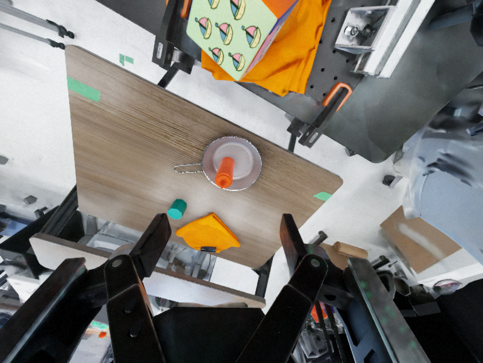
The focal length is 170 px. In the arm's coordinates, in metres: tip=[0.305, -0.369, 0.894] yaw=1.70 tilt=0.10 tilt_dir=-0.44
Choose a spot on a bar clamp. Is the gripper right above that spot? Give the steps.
Bar clamp: at (168, 24)
Going straight down, the gripper lands at: (248, 94)
Error right in the picture: about -0.091 m
Error up in the picture: about 0.151 m
Picture right, in the arm's axes = (cos(yaw), sin(yaw)) = (cos(1.70), sin(1.70)) = (-0.129, 0.992)
Picture up, in the arm's axes = (-sin(yaw), cos(yaw)) = (-0.992, -0.129)
Move = error right * picture right + error up * picture up = -0.091 * (-0.129, 0.992) + 0.151 * (-0.992, -0.129) = (-0.138, -0.110) m
Target = tip + move = (0.305, -0.369) + (-0.138, -0.110) = (0.167, -0.479) m
Length of the move = sqrt((-0.138)^2 + (-0.110)^2) = 0.176 m
Lined up (within 0.02 m)? 0.176 >= 0.02, so no
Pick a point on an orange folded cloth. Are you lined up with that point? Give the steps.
Orange folded cloth: at (205, 227)
Going straight down, the gripper lands at: (248, 94)
Error right in the picture: about -0.105 m
Error up in the picture: about -0.285 m
Picture right, in the arm's axes = (cos(yaw), sin(yaw)) = (cos(1.70), sin(1.70)) = (-0.129, 0.992)
Picture up, in the arm's axes = (-sin(yaw), cos(yaw)) = (-0.992, -0.129)
Move = error right * picture right + error up * picture up = -0.105 * (-0.129, 0.992) + (-0.285) * (-0.992, -0.129) = (0.296, -0.067) m
Target = tip + move = (0.305, -0.369) + (0.296, -0.067) = (0.601, -0.436) m
Length of the move = sqrt(0.296^2 + (-0.067)^2) = 0.303 m
Lined up (within 0.02 m)? 0.303 >= 0.02, so no
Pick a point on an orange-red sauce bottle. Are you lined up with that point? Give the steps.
Orange-red sauce bottle: at (222, 179)
Going straight down, the gripper lands at: (248, 94)
Error right in the picture: about -0.032 m
Error up in the picture: about -0.069 m
Picture right, in the arm's axes = (cos(yaw), sin(yaw)) = (cos(1.70), sin(1.70)) = (-0.129, 0.992)
Picture up, in the arm's axes = (-sin(yaw), cos(yaw)) = (-0.992, -0.129)
Move = error right * picture right + error up * picture up = -0.032 * (-0.129, 0.992) + (-0.069) * (-0.992, -0.129) = (0.073, -0.023) m
Target = tip + move = (0.305, -0.369) + (0.073, -0.023) = (0.378, -0.392) m
Length of the move = sqrt(0.073^2 + (-0.023)^2) = 0.077 m
Lined up (within 0.02 m)? 0.077 >= 0.02, so no
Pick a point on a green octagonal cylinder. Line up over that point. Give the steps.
Green octagonal cylinder: at (175, 208)
Going straight down, the gripper lands at: (248, 94)
Error right in the picture: about -0.169 m
Error up in the picture: about -0.198 m
Picture right, in the arm's axes = (cos(yaw), sin(yaw)) = (cos(1.70), sin(1.70)) = (-0.129, 0.992)
Picture up, in the arm's axes = (-sin(yaw), cos(yaw)) = (-0.992, -0.129)
Move = error right * picture right + error up * picture up = -0.169 * (-0.129, 0.992) + (-0.198) * (-0.992, -0.129) = (0.218, -0.142) m
Target = tip + move = (0.305, -0.369) + (0.218, -0.142) = (0.523, -0.511) m
Length of the move = sqrt(0.218^2 + (-0.142)^2) = 0.260 m
Already lined up (within 0.02 m)? 0.260 >= 0.02, so no
